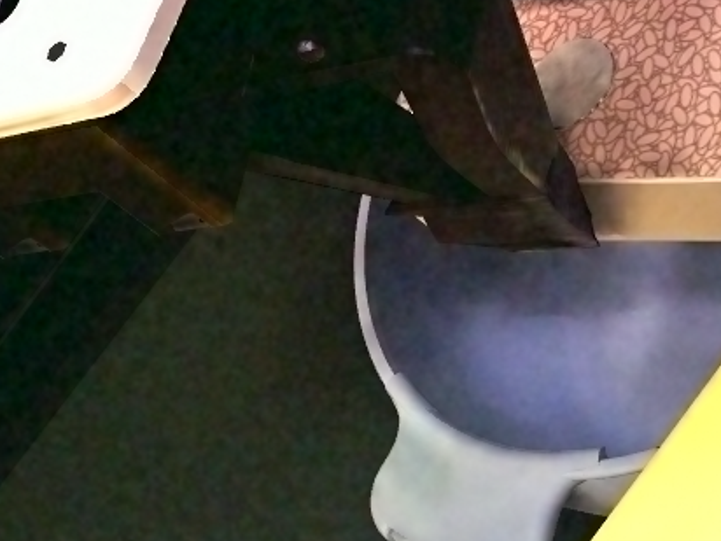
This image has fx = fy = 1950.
1. How far away does pixel (300, 144) sit from the point where this was shot (mm)?
Roughly 268 mm.
2. Kindly provide the distance between pixel (373, 281) and pixel (350, 387). (Unit: mm)
Best guess: 73 mm.
3. Where along the depth axis is pixel (373, 281), counting from the camera (mm)?
Pixel (373, 281) sits about 351 mm away.
4. Give me the depth of pixel (350, 387). (Unit: mm)
Approximately 420 mm.
5. Any idea how far pixel (156, 228) is from pixel (594, 140) (mm)?
Roughly 103 mm.
6. Pixel (594, 140) is how far from the camera (mm)?
About 300 mm.
7. What distance separates pixel (156, 228) from the camera (mm)?
It's about 217 mm away.
8. Tell me which of pixel (203, 200) and pixel (658, 154) is more distant from the lens.
I think pixel (658, 154).
